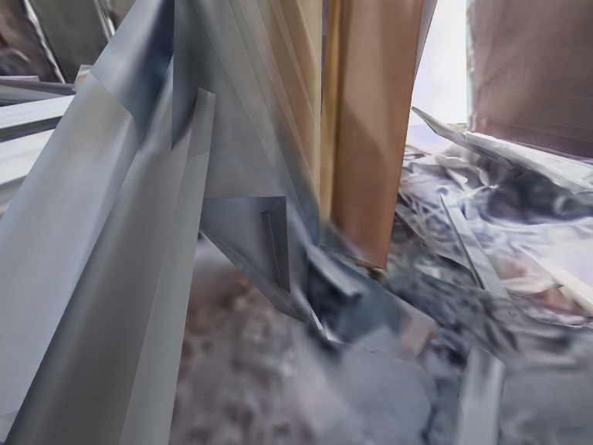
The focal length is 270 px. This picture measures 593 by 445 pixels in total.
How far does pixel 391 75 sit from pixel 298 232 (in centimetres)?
20.5

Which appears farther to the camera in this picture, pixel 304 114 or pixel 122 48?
pixel 304 114

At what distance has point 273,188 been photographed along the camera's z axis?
0.457 feet

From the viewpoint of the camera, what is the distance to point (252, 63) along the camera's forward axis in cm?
12.5

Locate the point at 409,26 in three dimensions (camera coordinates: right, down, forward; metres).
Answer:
(0.113, -0.196, 0.266)

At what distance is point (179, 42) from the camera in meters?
0.070

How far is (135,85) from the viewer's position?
0.317 feet

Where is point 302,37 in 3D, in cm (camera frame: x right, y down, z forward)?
(0.5, -14.9, 21.4)

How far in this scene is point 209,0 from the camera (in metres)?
0.088

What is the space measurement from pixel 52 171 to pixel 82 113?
0.076 ft

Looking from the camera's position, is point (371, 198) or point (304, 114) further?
point (371, 198)

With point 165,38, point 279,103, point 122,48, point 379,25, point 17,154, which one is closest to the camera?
point 122,48

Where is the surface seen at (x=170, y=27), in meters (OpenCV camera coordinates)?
(-0.062, -0.096, 0.131)

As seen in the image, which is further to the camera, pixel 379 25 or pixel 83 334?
pixel 379 25

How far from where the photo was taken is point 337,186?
30.5cm

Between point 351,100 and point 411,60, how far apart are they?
6.8cm

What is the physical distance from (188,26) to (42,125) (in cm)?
27.8

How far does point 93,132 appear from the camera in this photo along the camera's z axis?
0.245 feet

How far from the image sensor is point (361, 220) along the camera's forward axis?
29.9 centimetres

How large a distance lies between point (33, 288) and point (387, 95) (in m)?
0.306

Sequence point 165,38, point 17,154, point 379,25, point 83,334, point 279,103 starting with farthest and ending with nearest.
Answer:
point 379,25 → point 17,154 → point 279,103 → point 165,38 → point 83,334

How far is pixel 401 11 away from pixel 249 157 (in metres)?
0.271

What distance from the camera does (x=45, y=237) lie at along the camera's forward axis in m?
0.055
